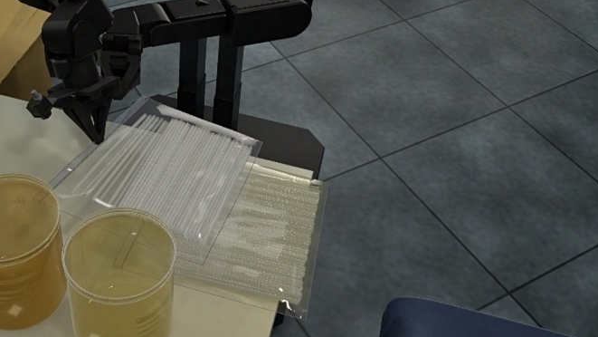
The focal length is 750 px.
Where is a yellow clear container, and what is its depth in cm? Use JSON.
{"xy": [121, 280], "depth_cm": 109.8}
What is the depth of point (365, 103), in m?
2.77
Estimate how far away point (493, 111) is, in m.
2.78
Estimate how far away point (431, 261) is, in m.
2.25
